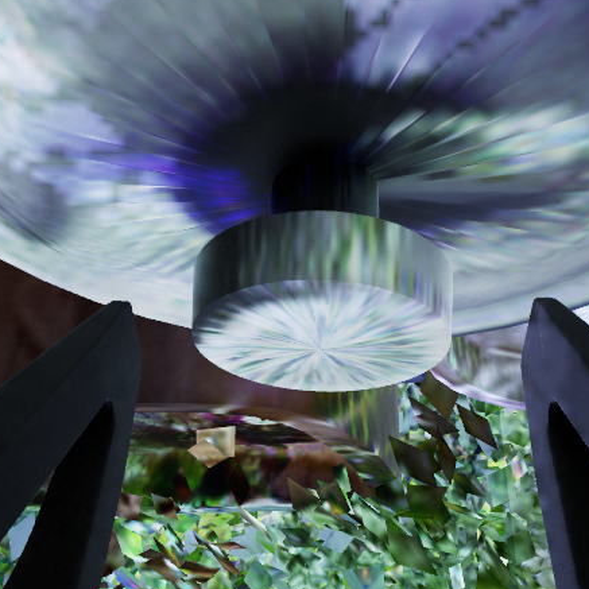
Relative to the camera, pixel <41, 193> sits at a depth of 0.140 m.
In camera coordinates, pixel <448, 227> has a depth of 0.136 m.
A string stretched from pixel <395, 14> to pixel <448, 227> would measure 0.050 m.
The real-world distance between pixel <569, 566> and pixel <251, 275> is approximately 0.054 m.
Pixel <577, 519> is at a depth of 0.097 m.
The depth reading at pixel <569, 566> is 0.097 m.
